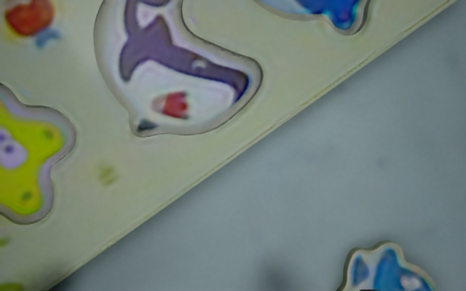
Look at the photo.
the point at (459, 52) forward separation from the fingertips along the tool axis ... 10.9 centimetres.
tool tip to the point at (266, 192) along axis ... 6.5 centimetres.
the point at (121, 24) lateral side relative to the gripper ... Left.
